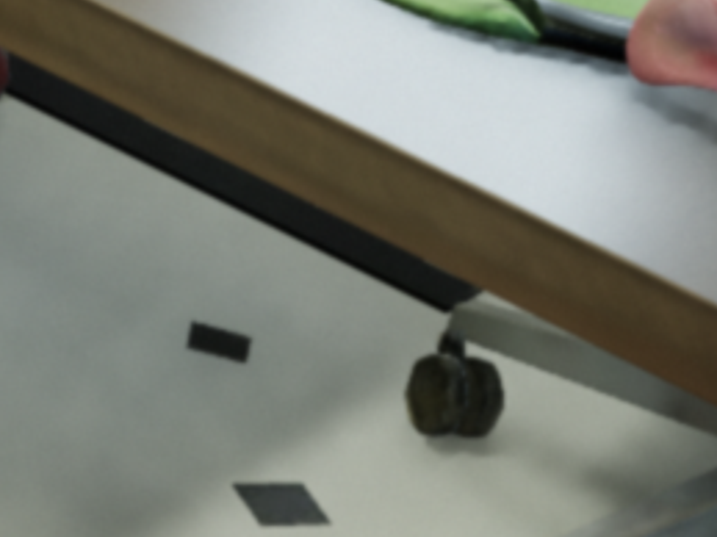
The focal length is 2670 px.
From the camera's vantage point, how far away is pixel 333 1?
49.5cm

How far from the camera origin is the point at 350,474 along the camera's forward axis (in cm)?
190.6

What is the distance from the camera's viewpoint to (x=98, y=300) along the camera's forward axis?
2038 millimetres

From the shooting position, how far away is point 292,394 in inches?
78.53

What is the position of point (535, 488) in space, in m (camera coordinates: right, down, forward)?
(0.131, 0.163, 1.979)

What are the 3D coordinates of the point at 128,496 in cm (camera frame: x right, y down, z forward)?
(-15.0, 15.0, 178.0)

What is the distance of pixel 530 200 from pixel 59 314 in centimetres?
158.6

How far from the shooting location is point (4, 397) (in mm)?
1852

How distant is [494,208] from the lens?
426 millimetres

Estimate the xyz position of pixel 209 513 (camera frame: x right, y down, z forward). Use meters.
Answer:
(-0.099, 0.162, 1.793)

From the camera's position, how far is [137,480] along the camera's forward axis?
1803mm

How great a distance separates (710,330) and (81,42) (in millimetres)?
119

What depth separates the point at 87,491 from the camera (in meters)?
1.77

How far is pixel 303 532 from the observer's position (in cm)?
180.8
